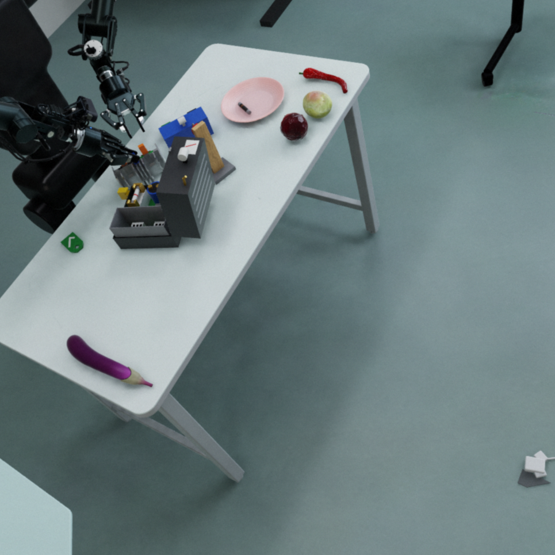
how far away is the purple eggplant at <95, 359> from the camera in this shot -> 1.38 m.
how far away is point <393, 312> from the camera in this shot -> 2.15 m.
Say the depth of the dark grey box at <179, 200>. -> 1.41 m.
